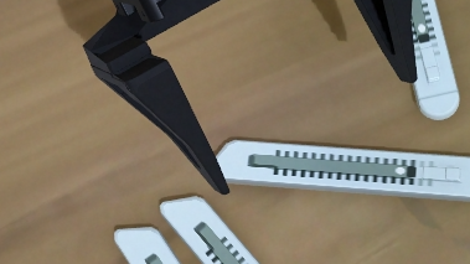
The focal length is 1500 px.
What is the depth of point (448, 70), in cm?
81.0
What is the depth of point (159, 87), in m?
0.625
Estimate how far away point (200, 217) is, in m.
0.796
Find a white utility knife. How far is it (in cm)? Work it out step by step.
Location: (308, 160)
Edges: (354, 193), (358, 148)
Span in pixels = √((358 - 354)² + (193 - 148)²) = 45 px
True span ≈ 2.4 cm
Distance from the camera = focal length × true span / span in pixels = 1500 × 2.4 / 45 = 80.0 cm
